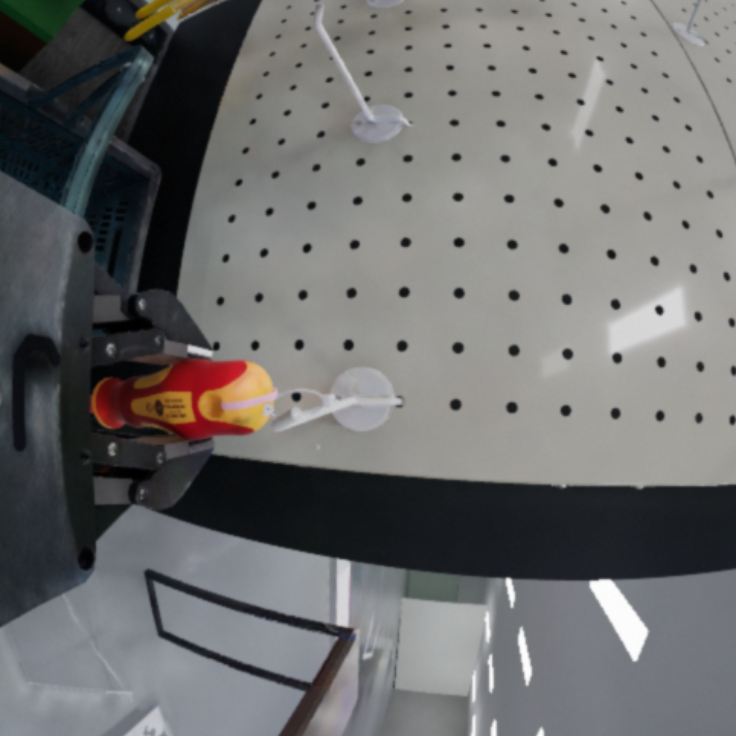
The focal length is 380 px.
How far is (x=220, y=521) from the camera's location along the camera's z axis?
0.925ft

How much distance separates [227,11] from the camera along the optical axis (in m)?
0.397

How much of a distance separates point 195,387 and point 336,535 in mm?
178

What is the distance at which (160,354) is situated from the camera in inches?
4.77

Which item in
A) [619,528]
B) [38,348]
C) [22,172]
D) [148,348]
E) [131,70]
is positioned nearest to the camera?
[38,348]

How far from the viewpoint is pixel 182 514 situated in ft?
0.965

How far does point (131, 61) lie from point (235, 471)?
32.3 cm

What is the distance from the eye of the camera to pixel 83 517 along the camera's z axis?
0.200ft

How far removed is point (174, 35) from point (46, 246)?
73.1cm

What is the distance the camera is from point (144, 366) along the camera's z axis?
342 mm

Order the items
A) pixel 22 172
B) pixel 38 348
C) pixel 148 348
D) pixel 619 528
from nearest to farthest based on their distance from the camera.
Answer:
pixel 38 348, pixel 148 348, pixel 619 528, pixel 22 172

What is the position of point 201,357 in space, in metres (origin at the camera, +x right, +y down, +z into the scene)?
(-0.069, -0.005, 0.147)

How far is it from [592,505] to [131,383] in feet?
0.930

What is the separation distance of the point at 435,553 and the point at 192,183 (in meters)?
0.431

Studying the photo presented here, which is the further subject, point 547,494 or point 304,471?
point 304,471

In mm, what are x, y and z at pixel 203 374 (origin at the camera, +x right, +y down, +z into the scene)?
(-60, 1, 129)

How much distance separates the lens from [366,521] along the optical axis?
10.01 inches

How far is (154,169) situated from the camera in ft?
1.047

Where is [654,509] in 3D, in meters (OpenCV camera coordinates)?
(0.207, 0.097, 0.204)

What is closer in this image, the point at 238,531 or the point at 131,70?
the point at 131,70

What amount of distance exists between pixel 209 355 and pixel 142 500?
7.1 cm

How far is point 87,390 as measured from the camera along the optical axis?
0.068 meters

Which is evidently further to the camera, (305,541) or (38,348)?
(305,541)
